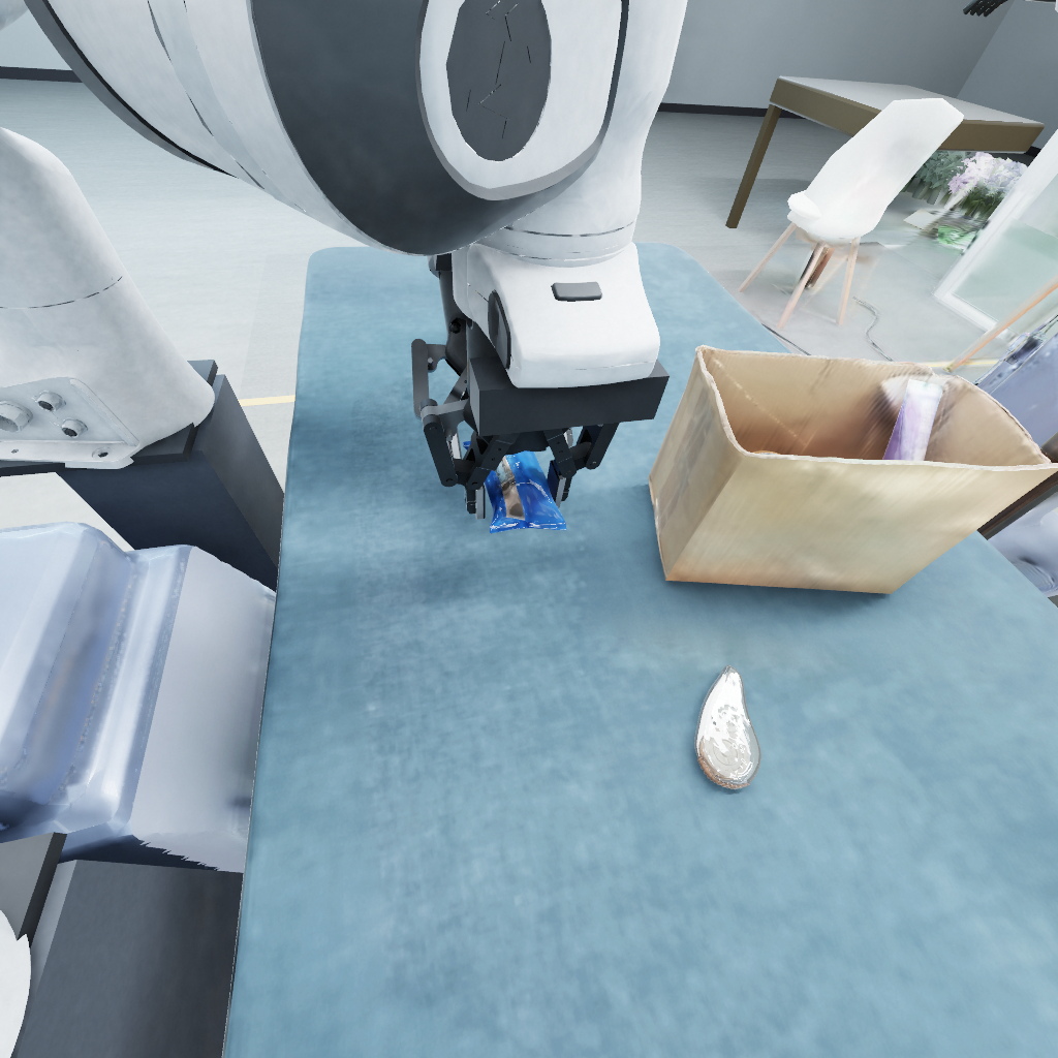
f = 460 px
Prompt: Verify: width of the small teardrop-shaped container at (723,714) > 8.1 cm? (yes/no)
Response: no

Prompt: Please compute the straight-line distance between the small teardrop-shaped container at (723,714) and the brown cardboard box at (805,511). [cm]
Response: 16.4

